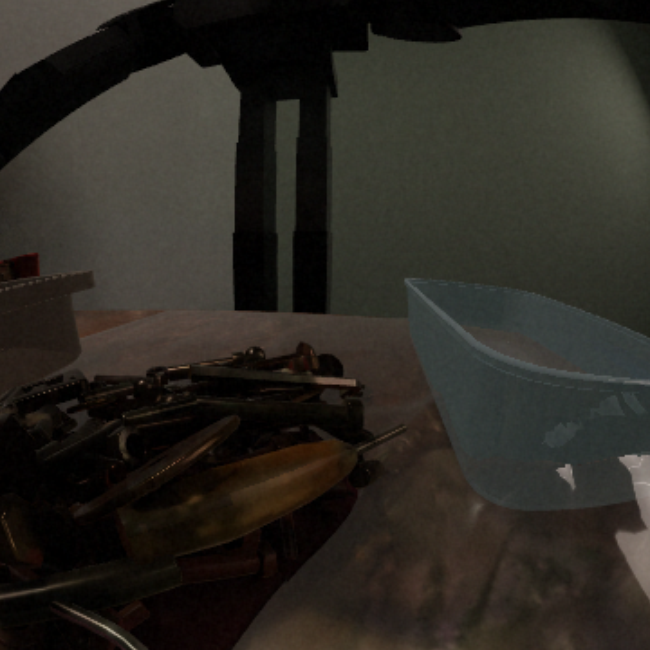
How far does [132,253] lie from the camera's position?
84.3cm

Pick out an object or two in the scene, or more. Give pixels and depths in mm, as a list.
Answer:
- thin metal bar [241, 374]: 100 mm
- small yellow screwdriver [167, 526]: 35 mm
- translucent plastic box [649, 416]: 53 mm

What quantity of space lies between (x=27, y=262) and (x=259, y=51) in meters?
0.420

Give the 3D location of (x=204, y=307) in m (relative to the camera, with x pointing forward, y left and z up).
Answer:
(1.344, 0.497, 0.077)

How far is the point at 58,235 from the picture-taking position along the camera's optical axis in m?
0.559

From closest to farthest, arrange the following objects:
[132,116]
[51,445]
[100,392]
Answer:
[51,445]
[100,392]
[132,116]

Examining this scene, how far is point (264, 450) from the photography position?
0.222 ft

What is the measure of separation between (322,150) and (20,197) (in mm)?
580

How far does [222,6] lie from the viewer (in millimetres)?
294

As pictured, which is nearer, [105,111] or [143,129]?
[105,111]

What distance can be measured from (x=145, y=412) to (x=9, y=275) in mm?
290

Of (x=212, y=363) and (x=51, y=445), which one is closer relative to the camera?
(x=51, y=445)

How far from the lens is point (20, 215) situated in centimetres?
44.5

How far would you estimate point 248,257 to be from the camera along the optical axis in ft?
1.629

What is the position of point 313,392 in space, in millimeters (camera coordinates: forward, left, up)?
(117, 4, -24)

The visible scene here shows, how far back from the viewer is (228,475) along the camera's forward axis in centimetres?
4.6

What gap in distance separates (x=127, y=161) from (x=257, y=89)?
55.1 cm

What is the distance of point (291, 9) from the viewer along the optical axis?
11.47 inches
